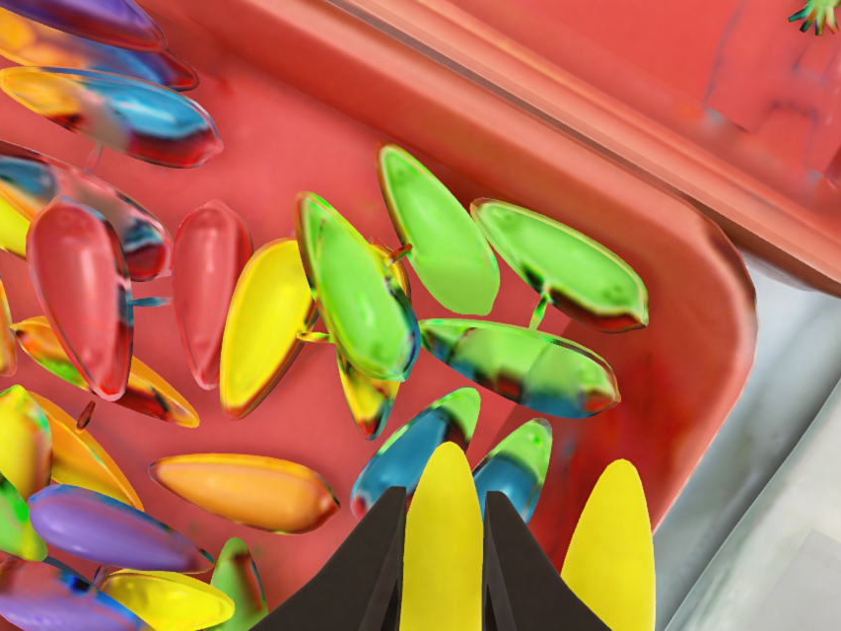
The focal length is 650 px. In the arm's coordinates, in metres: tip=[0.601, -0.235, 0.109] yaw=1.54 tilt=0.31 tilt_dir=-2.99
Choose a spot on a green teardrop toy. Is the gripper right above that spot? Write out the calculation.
Green teardrop toy: at (365, 283)
Where the gripper would land: (461, 426)
Offset right in the picture ≈ -0.024 m
Offset up in the picture ≈ 0.035 m
Picture right, in the arm's axes = (cos(yaw), sin(yaw)) = (cos(1.54), sin(1.54)) = (0.031, 1.000)
Picture up, in the arm's axes = (-sin(yaw), cos(yaw)) = (-1.000, 0.031)
Move = offset right × picture right + offset up × picture up = -0.024 × (0.031, 1.000) + 0.035 × (-1.000, 0.031) = (-0.036, -0.023) m
Target = tip + move = (0.601, -0.235) + (-0.036, -0.023) = (0.565, -0.258) m
Distance to move = √((-0.036)² + (-0.023)²) = 0.043 m
Lined up (within 0.02 m)? 0.043 ≥ 0.02, so no
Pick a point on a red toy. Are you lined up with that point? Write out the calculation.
Red toy: at (70, 286)
Where the gripper would land: (461, 426)
Offset right in the picture ≈ -0.097 m
Offset up in the picture ≈ 0.032 m
Picture right, in the arm's axes = (cos(yaw), sin(yaw)) = (cos(1.54), sin(1.54)) = (0.031, 1.000)
Picture up, in the arm's axes = (-sin(yaw), cos(yaw)) = (-1.000, 0.031)
Move = offset right × picture right + offset up × picture up = -0.097 × (0.031, 1.000) + 0.032 × (-1.000, 0.031) = (-0.035, -0.096) m
Target = tip + move = (0.601, -0.235) + (-0.035, -0.096) = (0.566, -0.331) m
Distance to move = √((-0.035)² + (-0.096)²) = 0.102 m
Lined up (within 0.02 m)? 0.102 ≥ 0.02, so no
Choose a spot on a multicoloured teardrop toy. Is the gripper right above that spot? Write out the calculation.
Multicoloured teardrop toy: at (171, 139)
Where the gripper would land: (461, 426)
Offset right in the picture ≈ -0.079 m
Offset up in the picture ≈ 0.070 m
Picture right, in the arm's axes = (cos(yaw), sin(yaw)) = (cos(1.54), sin(1.54)) = (0.031, 1.000)
Picture up, in the arm's axes = (-sin(yaw), cos(yaw)) = (-1.000, 0.031)
Move = offset right × picture right + offset up × picture up = -0.079 × (0.031, 1.000) + 0.070 × (-1.000, 0.031) = (-0.072, -0.077) m
Target = tip + move = (0.601, -0.235) + (-0.072, -0.077) = (0.529, -0.312) m
Distance to move = √((-0.072)² + (-0.077)²) = 0.105 m
Lined up (within 0.02 m)? 0.105 ≥ 0.02, so no
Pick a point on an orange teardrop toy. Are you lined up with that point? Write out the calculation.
Orange teardrop toy: at (289, 502)
Where the gripper would land: (461, 426)
Offset right in the picture ≈ -0.046 m
Offset up in the picture ≈ -0.025 m
Picture right, in the arm's axes = (cos(yaw), sin(yaw)) = (cos(1.54), sin(1.54)) = (0.031, 1.000)
Picture up, in the arm's axes = (-sin(yaw), cos(yaw)) = (-1.000, 0.031)
Move = offset right × picture right + offset up × picture up = -0.046 × (0.031, 1.000) + (-0.025) × (-1.000, 0.031) = (0.024, -0.047) m
Target = tip + move = (0.601, -0.235) + (0.024, -0.047) = (0.625, -0.282) m
Distance to move = √(0.024² + (-0.047)²) = 0.053 m
Lined up (within 0.02 m)? 0.053 ≥ 0.02, so no
